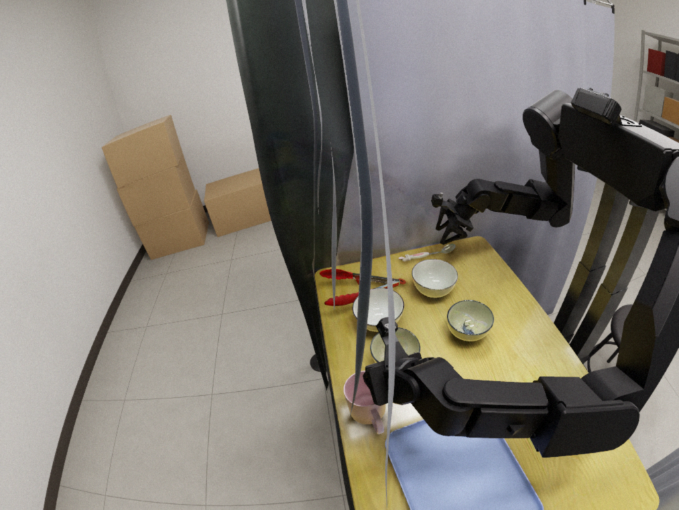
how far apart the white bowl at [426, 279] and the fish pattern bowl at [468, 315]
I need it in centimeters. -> Just about 17.6 cm.
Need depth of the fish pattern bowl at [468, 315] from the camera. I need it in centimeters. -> The camera is 76.7 cm from the fish pattern bowl at [468, 315].
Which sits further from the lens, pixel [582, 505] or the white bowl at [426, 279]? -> I think the white bowl at [426, 279].
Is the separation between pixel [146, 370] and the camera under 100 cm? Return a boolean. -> false
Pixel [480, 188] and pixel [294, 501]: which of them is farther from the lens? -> Pixel [294, 501] sits farther back.
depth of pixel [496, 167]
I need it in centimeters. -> Approximately 92.5 cm.
